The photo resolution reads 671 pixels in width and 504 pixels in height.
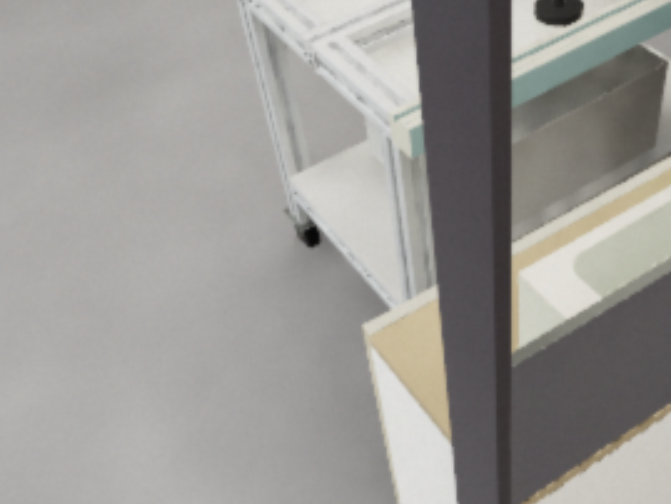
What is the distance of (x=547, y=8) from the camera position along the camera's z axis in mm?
1034

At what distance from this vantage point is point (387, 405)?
32.96 inches

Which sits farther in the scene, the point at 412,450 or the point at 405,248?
the point at 405,248

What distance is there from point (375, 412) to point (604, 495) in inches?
21.22

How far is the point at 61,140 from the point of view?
179.0 cm

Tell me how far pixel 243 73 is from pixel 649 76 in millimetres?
941

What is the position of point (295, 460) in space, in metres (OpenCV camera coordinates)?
(-0.053, 0.285, 1.207)

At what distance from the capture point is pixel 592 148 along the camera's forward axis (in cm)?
119.7

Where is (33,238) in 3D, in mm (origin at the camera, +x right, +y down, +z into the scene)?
(-534, -24, 1600)

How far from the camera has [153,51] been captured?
6.472 feet

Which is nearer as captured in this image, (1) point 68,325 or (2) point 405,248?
(2) point 405,248

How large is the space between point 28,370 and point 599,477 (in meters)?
0.973

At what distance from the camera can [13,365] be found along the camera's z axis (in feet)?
4.594

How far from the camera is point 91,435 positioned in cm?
128.7

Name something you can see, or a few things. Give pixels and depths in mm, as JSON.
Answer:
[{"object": "long rectangular panel", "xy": [555, 225], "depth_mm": 841}]

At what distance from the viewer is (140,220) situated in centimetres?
159.1

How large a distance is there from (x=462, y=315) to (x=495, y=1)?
224mm

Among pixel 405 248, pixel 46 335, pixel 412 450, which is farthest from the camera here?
pixel 46 335
